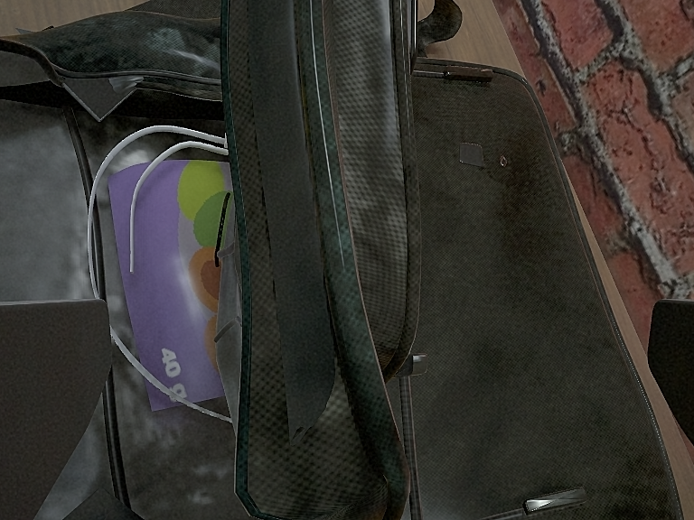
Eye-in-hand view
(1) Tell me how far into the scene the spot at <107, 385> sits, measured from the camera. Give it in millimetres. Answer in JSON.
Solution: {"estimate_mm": 394}
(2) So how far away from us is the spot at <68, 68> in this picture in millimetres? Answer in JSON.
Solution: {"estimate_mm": 436}
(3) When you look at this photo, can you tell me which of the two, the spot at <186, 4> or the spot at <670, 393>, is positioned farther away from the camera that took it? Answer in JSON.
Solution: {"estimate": "spot at <186, 4>"}
